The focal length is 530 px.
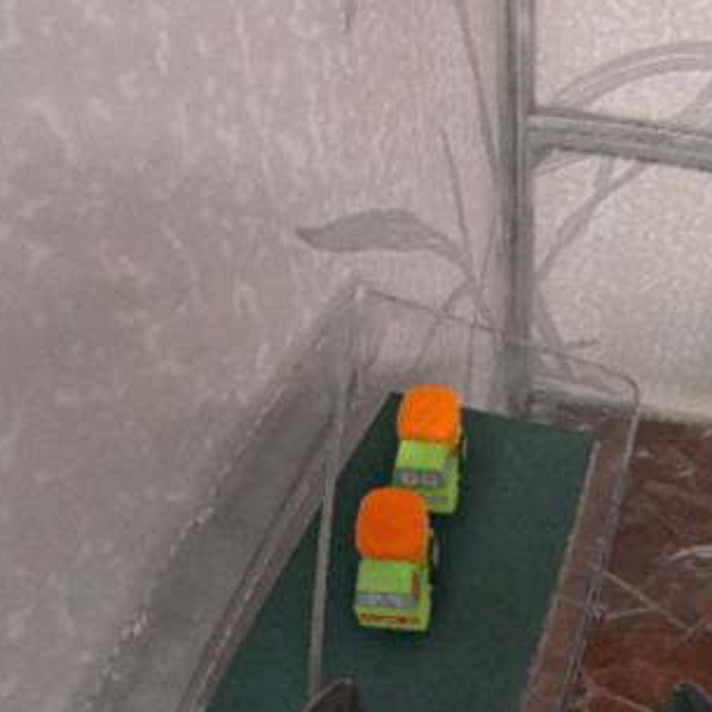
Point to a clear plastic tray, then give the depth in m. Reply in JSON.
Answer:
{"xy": [183, 607], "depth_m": 0.185}

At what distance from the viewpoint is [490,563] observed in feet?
0.657

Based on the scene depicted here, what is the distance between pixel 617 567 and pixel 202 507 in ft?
1.593

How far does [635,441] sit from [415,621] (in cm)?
54.3

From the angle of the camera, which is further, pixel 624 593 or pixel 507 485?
pixel 624 593

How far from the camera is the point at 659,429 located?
1.986 feet

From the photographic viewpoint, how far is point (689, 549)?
0.479m

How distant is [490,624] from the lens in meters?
0.181

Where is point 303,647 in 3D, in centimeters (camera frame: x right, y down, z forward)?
(-2.8, 11.6, 19.3)

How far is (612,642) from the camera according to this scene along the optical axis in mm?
435

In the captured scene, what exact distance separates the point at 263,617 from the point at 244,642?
14 mm

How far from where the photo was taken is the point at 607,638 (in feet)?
1.445

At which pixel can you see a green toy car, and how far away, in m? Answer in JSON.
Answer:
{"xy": [429, 467], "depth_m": 0.209}

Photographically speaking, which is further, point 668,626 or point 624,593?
point 624,593

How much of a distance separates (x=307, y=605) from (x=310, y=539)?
0.032 metres

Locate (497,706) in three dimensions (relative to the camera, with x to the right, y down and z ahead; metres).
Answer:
(0.044, 0.127, 0.157)

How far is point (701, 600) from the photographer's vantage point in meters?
0.432

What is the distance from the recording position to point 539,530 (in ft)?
0.672

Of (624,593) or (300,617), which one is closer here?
(300,617)
